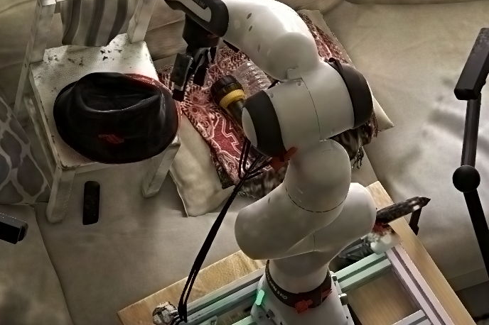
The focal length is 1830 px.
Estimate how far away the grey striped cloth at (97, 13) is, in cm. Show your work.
Actual size ≈ 15.7 cm
Opposite edges: (61, 18), (136, 9)
Size in pixels = √((136 − 61)² + (18 − 9)²) = 76 px
Depth = focal length × actual size ÷ size in pixels = 1830 × 15.7 ÷ 76 = 378.0 cm
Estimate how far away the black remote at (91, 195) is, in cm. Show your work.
Actual size ≈ 10.0 cm
Opposite edges: (90, 224), (92, 180)
Size in pixels = √((92 − 90)² + (224 − 180)²) = 44 px
Depth = focal length × actual size ÷ size in pixels = 1830 × 10.0 ÷ 44 = 415.9 cm
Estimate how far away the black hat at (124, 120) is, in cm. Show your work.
Actual size ≈ 26.8 cm
Opposite edges: (54, 104), (176, 133)
Size in pixels = √((176 − 54)² + (133 − 104)²) = 125 px
Depth = focal length × actual size ÷ size in pixels = 1830 × 26.8 ÷ 125 = 392.4 cm
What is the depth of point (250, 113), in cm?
295.9
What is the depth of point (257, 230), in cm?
319.2
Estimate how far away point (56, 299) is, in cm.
388.8
